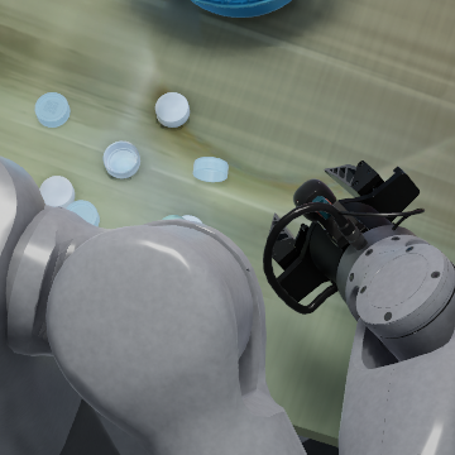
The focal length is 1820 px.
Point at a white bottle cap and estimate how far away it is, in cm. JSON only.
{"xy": [172, 109], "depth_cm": 174.3}
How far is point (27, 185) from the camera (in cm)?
113.9
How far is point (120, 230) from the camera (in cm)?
109.4
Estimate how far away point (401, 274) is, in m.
1.319
